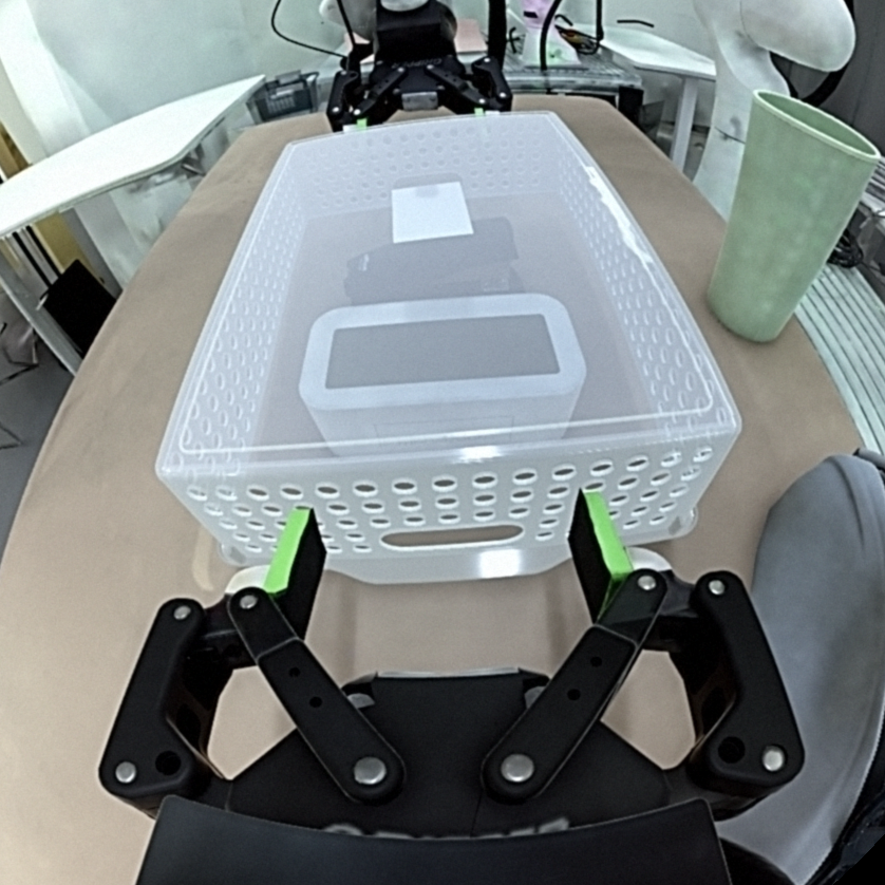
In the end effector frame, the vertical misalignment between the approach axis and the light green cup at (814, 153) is 6 inches up.
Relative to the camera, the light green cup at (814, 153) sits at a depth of 5 inches.
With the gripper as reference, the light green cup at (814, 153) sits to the right.
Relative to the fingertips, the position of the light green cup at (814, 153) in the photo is higher.
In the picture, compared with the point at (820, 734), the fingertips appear higher.
